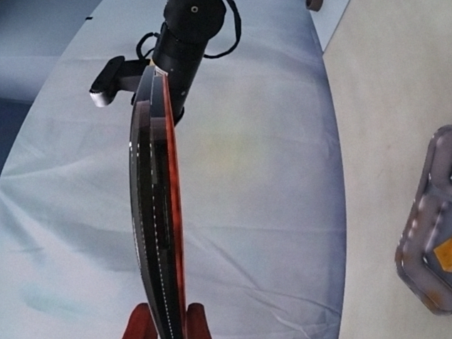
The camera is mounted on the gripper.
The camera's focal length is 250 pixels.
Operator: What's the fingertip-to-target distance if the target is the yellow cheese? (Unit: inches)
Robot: 13.2 in
